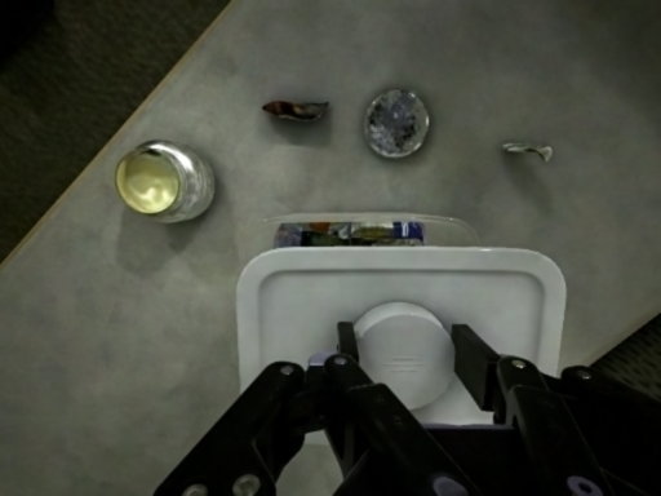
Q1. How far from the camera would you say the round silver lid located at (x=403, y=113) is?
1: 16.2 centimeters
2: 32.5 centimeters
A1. 2

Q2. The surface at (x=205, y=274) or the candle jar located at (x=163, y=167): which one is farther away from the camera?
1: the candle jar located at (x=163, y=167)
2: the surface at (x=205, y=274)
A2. 2

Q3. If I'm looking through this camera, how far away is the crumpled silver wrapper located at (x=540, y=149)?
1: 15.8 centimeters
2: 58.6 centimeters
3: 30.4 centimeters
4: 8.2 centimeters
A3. 3

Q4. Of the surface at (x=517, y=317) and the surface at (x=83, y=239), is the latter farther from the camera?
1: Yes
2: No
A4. 1

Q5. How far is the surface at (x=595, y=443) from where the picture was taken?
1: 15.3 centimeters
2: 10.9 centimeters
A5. 2

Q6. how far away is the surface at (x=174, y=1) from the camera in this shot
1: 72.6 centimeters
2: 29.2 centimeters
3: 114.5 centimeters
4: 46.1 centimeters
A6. 1

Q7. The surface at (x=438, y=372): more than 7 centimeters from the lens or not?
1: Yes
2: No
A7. 1

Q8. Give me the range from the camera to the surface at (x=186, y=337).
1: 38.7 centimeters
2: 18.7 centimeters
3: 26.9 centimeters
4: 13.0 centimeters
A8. 1

